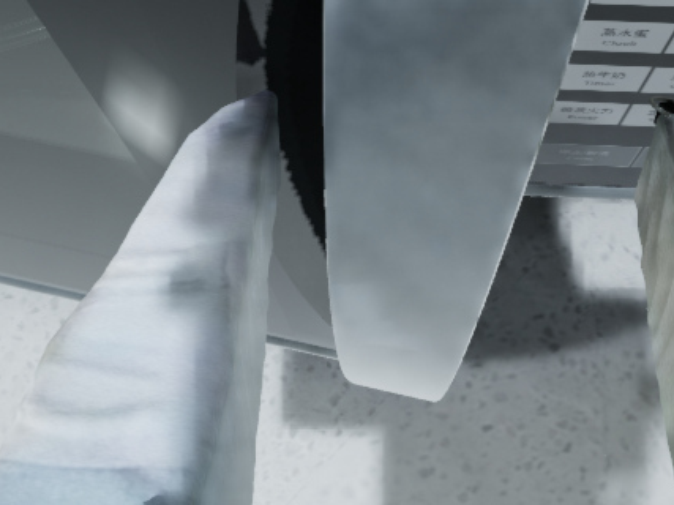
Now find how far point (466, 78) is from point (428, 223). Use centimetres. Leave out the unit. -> 2.5
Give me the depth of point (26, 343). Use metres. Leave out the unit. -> 0.332
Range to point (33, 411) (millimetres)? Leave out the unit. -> 72
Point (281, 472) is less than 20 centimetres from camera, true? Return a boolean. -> False
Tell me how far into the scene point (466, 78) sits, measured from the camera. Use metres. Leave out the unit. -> 0.078
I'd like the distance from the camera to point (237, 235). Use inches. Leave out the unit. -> 3.5
